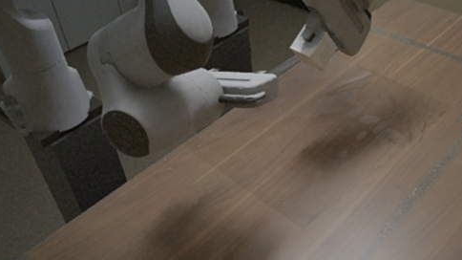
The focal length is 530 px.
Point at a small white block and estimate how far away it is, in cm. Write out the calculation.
Location: (319, 49)
Edge pixels: (297, 36), (331, 58)
Apparent size = sqrt((331 - 297)^2 + (58 - 36)^2) = 40 px
Actual size: about 7.4 cm
Distance = focal length * actual size / apparent size = 530 * 7.4 / 40 = 98.0 cm
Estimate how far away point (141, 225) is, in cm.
96.8
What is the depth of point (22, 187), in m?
2.33
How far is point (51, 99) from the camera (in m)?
1.11
